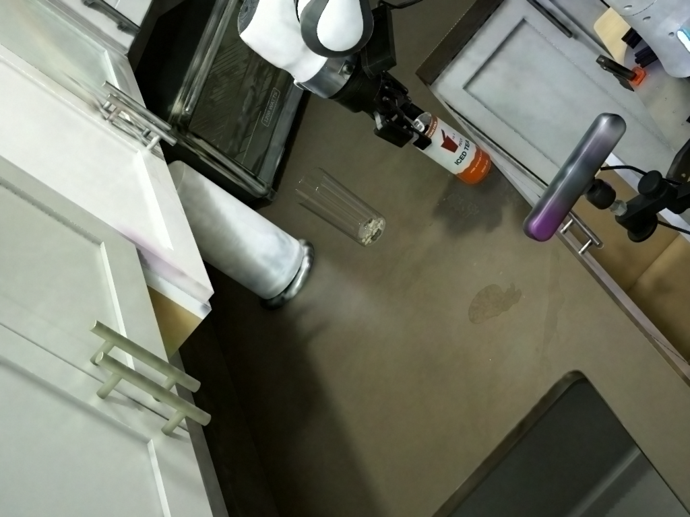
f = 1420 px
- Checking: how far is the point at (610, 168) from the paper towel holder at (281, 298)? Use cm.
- 105 cm
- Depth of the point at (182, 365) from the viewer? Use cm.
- 256 cm
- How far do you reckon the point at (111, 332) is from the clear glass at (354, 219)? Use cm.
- 113 cm
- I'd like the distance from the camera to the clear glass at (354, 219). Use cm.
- 245 cm
